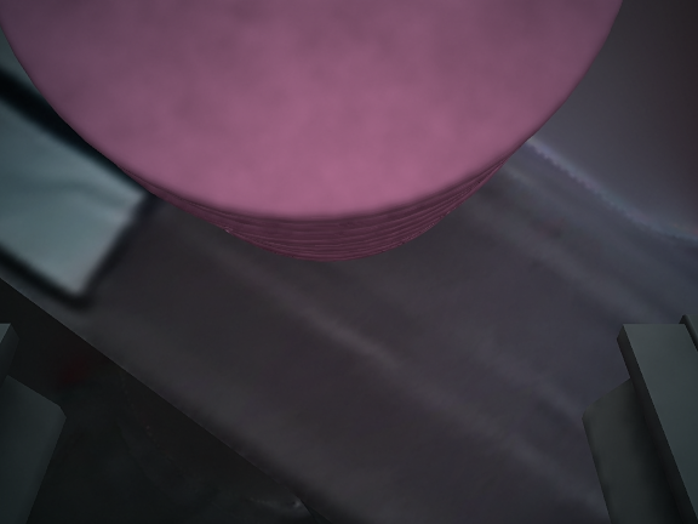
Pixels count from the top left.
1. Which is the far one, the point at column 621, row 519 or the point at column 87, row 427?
the point at column 87, row 427
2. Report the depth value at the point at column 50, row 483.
29.5 inches
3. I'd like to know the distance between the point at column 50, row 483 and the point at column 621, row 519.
31.7 inches
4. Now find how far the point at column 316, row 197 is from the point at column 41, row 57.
1.6 inches
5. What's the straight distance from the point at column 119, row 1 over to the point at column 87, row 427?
29.9 inches
